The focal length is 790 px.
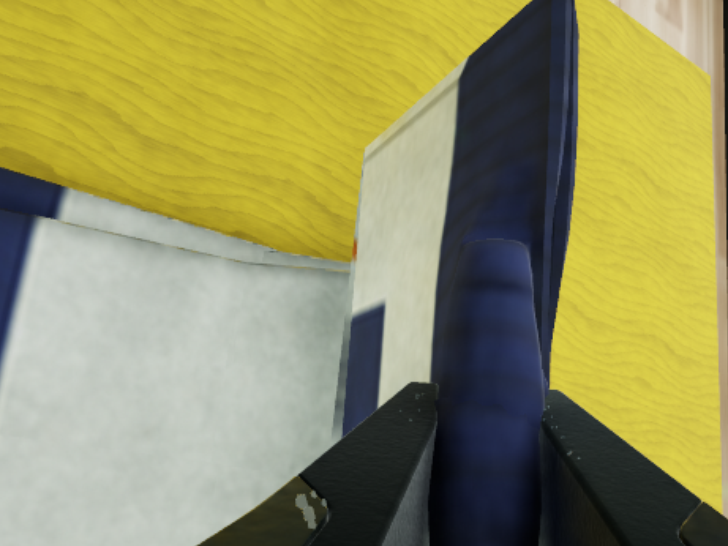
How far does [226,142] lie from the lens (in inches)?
9.49

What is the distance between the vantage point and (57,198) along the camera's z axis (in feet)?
0.669

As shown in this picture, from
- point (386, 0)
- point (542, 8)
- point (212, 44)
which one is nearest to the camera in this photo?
point (542, 8)

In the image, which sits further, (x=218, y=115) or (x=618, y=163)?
(x=618, y=163)

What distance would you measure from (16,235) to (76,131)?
3.7 cm

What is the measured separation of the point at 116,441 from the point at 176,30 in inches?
4.73

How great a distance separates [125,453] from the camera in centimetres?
19.7

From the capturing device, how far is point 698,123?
1.351ft

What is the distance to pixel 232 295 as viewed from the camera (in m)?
0.222

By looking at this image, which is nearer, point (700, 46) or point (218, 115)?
point (218, 115)

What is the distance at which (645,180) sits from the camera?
0.371 metres

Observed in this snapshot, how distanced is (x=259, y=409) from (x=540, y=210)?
0.128 m

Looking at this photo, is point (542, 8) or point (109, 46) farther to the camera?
point (109, 46)

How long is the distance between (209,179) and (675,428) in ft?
0.775

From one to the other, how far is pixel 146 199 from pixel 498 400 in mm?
156

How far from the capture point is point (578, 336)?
12.60 inches

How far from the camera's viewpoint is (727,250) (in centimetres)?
61.0

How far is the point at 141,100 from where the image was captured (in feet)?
0.747

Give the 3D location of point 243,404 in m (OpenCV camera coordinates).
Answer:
(-0.032, 0.036, 0.217)

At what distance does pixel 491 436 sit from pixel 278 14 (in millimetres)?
207

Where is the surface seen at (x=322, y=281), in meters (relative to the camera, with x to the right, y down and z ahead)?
(-0.012, 0.003, 0.241)

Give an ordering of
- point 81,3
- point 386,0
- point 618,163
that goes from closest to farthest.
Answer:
point 81,3, point 386,0, point 618,163

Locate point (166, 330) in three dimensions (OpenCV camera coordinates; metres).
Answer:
(-0.051, 0.015, 0.209)
